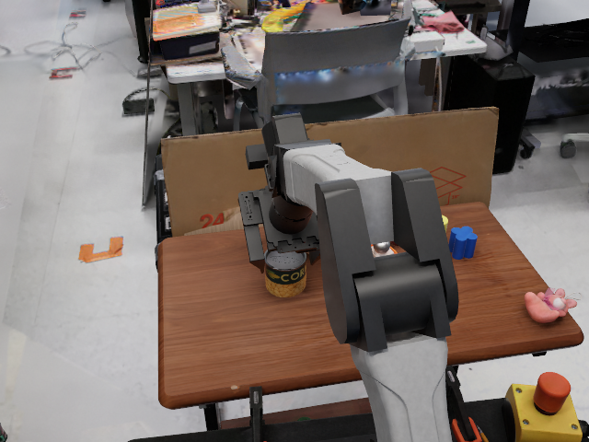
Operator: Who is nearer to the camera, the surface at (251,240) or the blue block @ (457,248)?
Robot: the surface at (251,240)
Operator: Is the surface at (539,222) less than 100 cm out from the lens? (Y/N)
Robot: N
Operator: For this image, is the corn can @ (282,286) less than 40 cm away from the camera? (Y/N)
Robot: N
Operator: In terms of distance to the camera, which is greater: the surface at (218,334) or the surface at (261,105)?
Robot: the surface at (261,105)
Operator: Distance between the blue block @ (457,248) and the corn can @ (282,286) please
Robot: 29.9 cm
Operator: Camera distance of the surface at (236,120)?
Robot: 238.6 cm
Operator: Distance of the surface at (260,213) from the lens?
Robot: 83.8 cm
